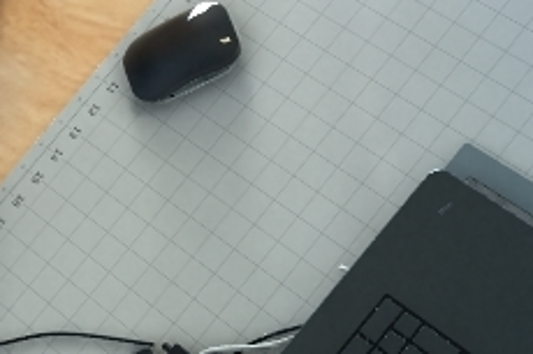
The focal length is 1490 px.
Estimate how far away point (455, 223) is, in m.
1.086
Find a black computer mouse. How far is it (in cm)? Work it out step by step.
Pixel: (205, 47)
Endpoints: (127, 81), (236, 27)
Size in the image = sqrt((236 - 127)^2 + (81 - 27)^2) = 122 px
Actual size ≈ 10.4 cm
Distance from the camera = focal length * actual size / size in the image = 1490 * 10.4 / 122 = 127.0 cm
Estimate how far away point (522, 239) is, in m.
1.064
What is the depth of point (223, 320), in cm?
116.4
